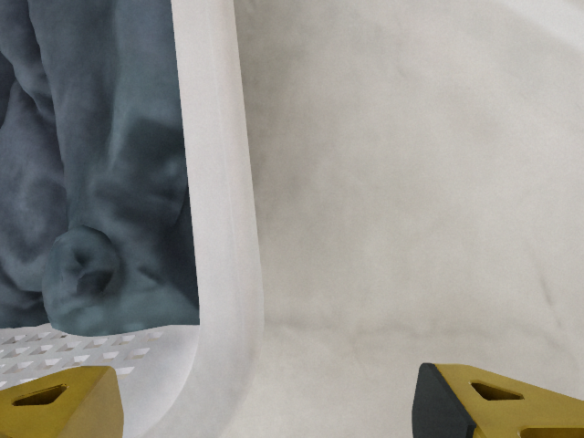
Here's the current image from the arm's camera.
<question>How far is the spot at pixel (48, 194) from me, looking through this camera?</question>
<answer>203 mm or so.</answer>
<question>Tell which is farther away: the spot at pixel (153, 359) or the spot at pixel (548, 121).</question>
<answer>The spot at pixel (548, 121) is more distant.</answer>
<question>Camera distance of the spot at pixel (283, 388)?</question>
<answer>That's 225 mm.</answer>
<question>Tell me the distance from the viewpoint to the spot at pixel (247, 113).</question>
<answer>It's about 236 mm away.</answer>
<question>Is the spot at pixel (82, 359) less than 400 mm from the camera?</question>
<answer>Yep.</answer>
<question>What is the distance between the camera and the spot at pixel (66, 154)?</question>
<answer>It's about 181 mm away.</answer>
